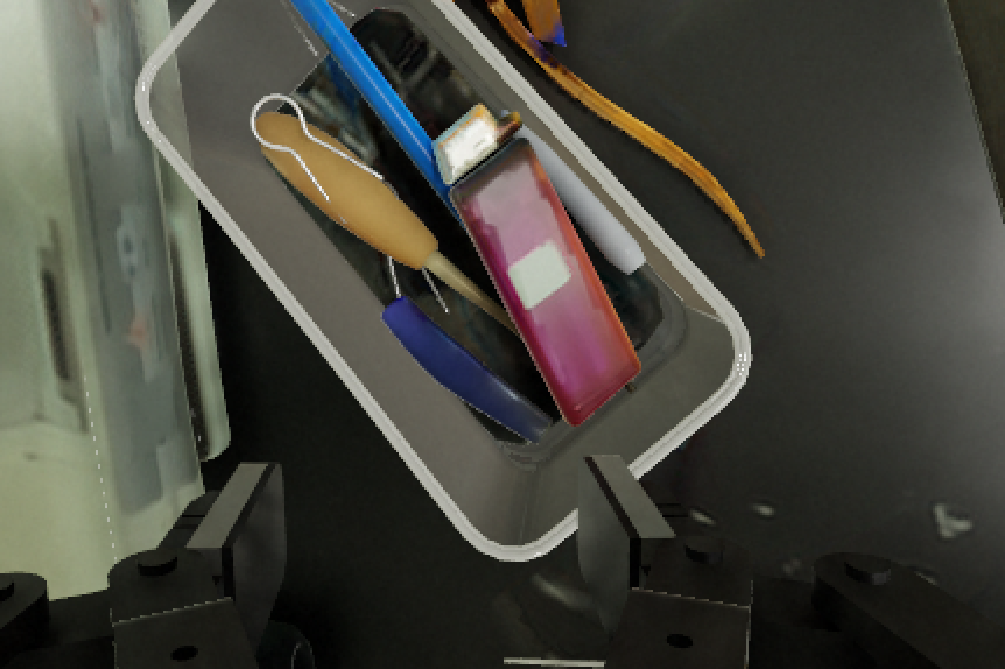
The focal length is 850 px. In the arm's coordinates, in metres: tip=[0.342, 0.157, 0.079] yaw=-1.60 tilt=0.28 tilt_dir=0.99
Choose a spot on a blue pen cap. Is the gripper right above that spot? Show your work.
Blue pen cap: pixel (455, 357)
Spot straight below the gripper: (504, 435)
Error right in the image: about -0.011 m
Error up in the image: about 0.023 m
Image right, in the arm's axes = (cos(yaw), sin(yaw)) = (cos(-1.60), sin(-1.60)) = (-0.029, -1.000)
Image up, in the arm's axes = (-sin(yaw), cos(yaw)) = (1.000, -0.029)
Move = error right * image right + error up * image up = -0.011 * (-0.029, -1.000) + 0.023 * (1.000, -0.029) = (0.023, 0.010) m
New position = tip + move = (0.342, 0.157) + (0.023, 0.010) = (0.365, 0.167) m
Length of the move = sqrt(0.023^2 + 0.010^2) = 0.025 m
Lined up (within 0.02 m)? 0.025 >= 0.02, so no
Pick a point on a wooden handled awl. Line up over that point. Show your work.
Wooden handled awl: pixel (418, 248)
Spot straight below the gripper: (504, 435)
Error right in the image: about -0.021 m
Error up in the image: about 0.052 m
Image right, in the arm's axes = (cos(yaw), sin(yaw)) = (cos(-1.60), sin(-1.60)) = (-0.029, -1.000)
Image up, in the arm's axes = (-sin(yaw), cos(yaw)) = (1.000, -0.029)
Move = error right * image right + error up * image up = -0.021 * (-0.029, -1.000) + 0.052 * (1.000, -0.029) = (0.053, 0.019) m
New position = tip + move = (0.342, 0.157) + (0.053, 0.019) = (0.395, 0.176) m
Length of the move = sqrt(0.053^2 + 0.019^2) = 0.056 m
Lined up before moving (within 0.02 m)? 0.056 >= 0.02, so no
